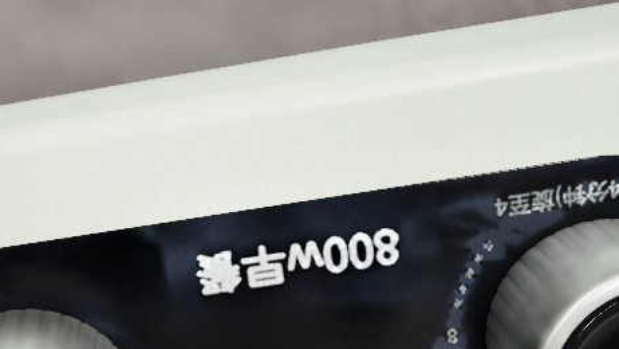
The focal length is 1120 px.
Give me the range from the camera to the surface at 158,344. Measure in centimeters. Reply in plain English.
The depth is 16.3 centimetres.
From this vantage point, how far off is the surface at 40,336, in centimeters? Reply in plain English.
Estimated at 15.0 centimetres.
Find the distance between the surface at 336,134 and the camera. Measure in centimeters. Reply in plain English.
Approximately 15.9 centimetres.
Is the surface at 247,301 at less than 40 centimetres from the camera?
yep
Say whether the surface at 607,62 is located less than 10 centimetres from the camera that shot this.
nope
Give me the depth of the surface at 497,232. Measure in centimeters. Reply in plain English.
Roughly 16.5 centimetres.
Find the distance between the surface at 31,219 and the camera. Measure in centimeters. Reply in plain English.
The depth is 15.6 centimetres.
